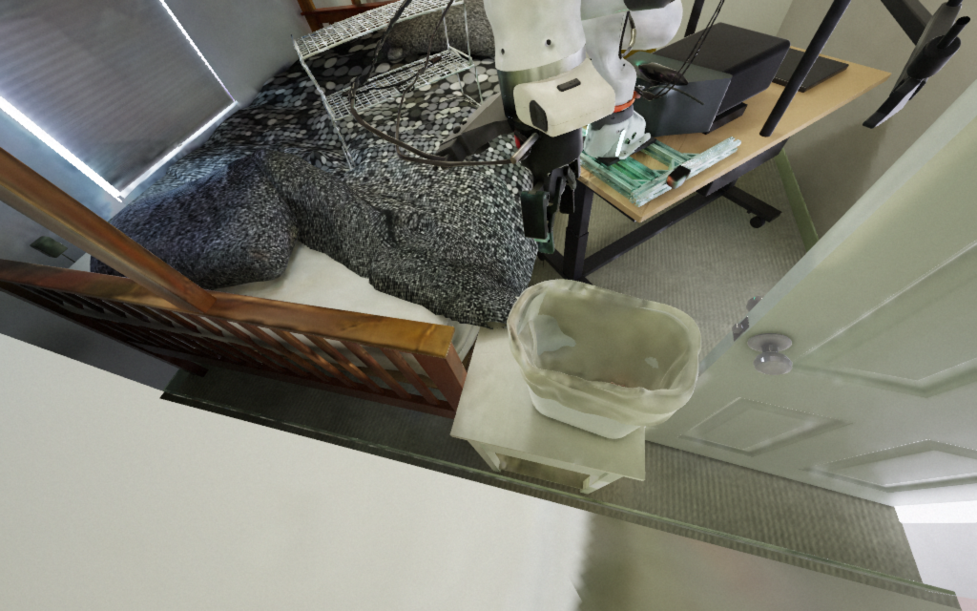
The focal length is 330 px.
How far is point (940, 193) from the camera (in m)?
0.345
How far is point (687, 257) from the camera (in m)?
1.729
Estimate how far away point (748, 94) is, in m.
1.127
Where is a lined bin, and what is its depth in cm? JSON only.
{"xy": [580, 343], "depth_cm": 67.0}
